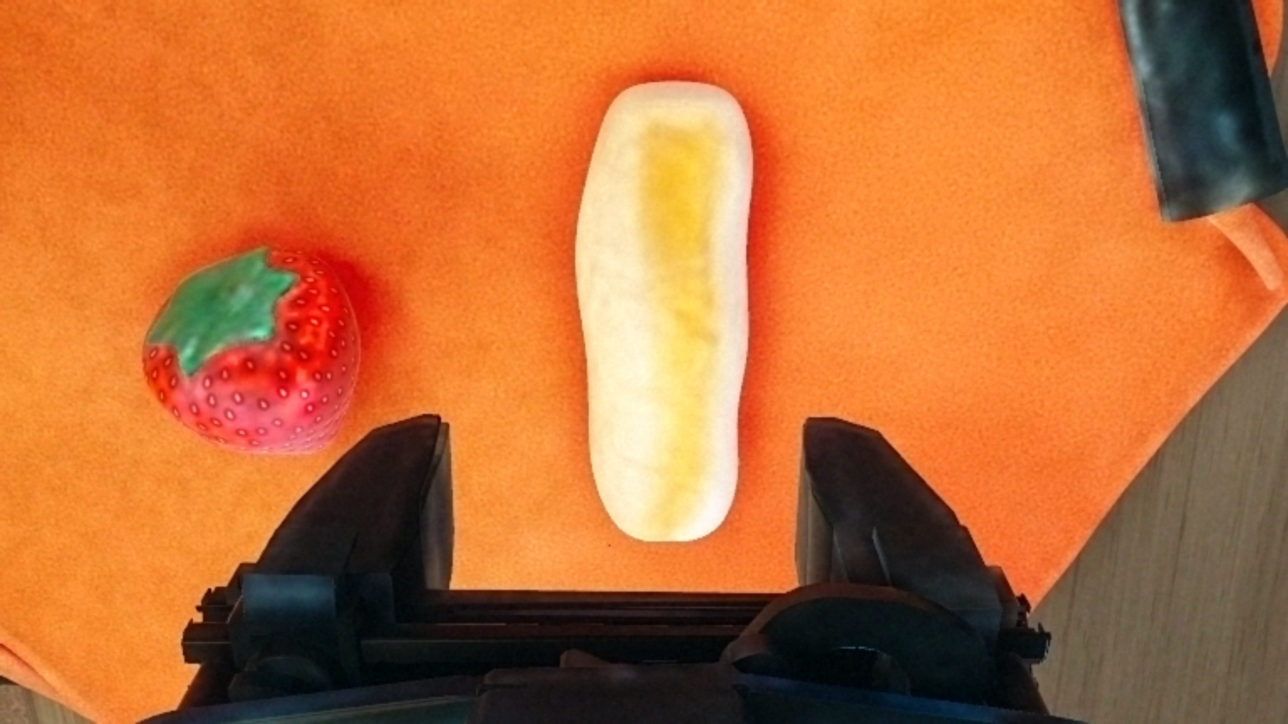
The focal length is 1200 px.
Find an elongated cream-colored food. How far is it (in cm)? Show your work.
Position in the image: (643, 232)
Endpoints: (654, 541), (667, 82)
Apparent size = sqrt((667 - 654)**2 + (541 - 82)**2) = 459 px
Real size ~ 9.3 cm
Depth = focal length * real size / apparent size = 1200 * 9.3 / 459 = 24.3 cm
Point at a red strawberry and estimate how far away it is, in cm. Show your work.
Position in the image: (242, 352)
Endpoints: (142, 350), (360, 350)
Apparent size = 360 - 142 = 218 px
Real size ~ 4.0 cm
Depth = focal length * real size / apparent size = 1200 * 4.0 / 218 = 22.0 cm
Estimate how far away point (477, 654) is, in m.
0.139
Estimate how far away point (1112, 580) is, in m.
0.275
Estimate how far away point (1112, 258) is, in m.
0.243
